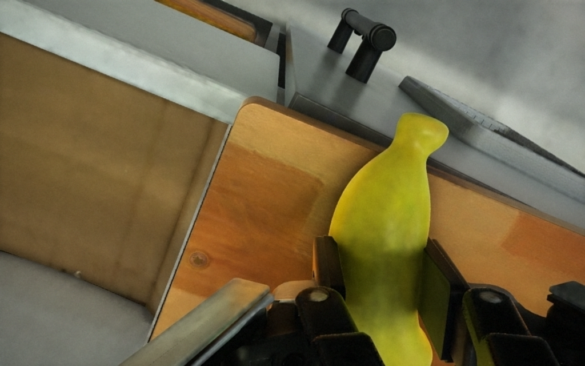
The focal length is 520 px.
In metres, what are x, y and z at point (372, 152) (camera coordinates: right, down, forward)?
(0.027, -0.010, 0.175)

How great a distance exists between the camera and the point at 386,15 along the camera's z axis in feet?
2.30

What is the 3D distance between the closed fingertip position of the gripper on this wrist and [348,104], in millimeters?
71

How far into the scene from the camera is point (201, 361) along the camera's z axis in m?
0.10

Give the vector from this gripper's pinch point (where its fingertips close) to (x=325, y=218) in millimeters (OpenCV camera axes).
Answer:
(-15, -14, 12)

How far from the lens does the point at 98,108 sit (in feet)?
0.83

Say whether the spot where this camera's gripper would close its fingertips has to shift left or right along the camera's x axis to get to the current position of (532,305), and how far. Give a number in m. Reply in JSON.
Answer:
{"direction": "right", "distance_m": 0.065}

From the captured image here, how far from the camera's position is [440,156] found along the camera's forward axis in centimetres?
20.4

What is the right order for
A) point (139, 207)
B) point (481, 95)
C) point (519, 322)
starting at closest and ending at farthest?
1. point (519, 322)
2. point (139, 207)
3. point (481, 95)

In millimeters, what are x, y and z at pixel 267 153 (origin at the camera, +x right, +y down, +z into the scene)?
(-9, -10, 174)

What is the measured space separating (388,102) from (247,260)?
0.15 metres

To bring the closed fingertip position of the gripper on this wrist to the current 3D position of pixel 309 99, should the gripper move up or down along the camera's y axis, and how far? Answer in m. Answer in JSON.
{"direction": "up", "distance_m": 0.055}

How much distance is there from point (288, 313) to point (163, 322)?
8.8 centimetres

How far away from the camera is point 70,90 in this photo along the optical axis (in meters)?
0.25

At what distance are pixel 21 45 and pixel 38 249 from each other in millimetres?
122

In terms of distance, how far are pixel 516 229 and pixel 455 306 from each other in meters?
0.07

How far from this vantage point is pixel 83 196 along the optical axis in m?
0.28

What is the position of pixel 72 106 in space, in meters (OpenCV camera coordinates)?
(-0.108, -0.038, 0.254)

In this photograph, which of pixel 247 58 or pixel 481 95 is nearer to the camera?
pixel 247 58

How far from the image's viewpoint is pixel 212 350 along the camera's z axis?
0.333 feet

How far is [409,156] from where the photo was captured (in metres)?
0.16

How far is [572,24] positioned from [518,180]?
1.887 feet

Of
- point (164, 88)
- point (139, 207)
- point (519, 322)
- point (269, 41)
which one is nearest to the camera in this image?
point (519, 322)

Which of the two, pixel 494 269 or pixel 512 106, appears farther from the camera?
pixel 512 106

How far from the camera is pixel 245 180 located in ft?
0.58

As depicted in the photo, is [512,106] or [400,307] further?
[512,106]

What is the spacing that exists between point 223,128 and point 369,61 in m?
0.12
